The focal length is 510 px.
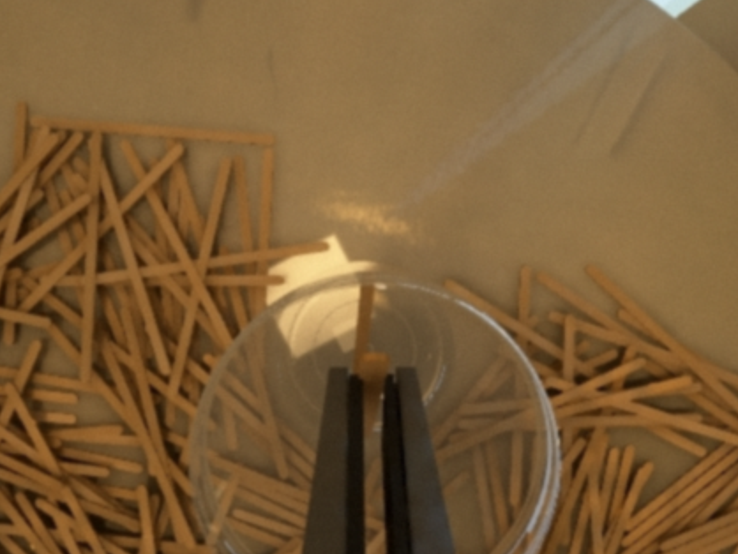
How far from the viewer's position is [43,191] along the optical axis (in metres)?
0.28

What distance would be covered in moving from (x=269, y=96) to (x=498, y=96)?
129 millimetres

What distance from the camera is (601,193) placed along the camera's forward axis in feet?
0.96

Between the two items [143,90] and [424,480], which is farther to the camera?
[143,90]

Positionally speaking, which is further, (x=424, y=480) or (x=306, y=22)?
(x=306, y=22)

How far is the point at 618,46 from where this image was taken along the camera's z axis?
0.946 ft

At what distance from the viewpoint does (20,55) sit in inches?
11.03

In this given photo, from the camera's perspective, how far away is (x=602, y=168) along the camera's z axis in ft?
0.96

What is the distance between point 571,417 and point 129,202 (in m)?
0.28

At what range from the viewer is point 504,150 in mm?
290

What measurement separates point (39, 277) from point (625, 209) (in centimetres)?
33.7

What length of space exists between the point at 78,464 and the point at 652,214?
0.36 meters

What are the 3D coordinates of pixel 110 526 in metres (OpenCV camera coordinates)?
(-0.153, 0.147, 0.296)

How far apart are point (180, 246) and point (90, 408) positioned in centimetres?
11.1

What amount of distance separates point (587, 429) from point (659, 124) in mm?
179

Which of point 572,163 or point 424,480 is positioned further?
point 572,163

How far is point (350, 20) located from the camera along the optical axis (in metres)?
0.28

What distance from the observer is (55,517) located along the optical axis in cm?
28.6

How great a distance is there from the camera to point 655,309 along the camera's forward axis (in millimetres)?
297

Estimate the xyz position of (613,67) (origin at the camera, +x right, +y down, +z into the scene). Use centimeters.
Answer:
(13.7, -11.7, 28.9)

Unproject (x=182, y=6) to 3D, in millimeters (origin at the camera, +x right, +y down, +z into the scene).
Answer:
(-104, -151, 281)
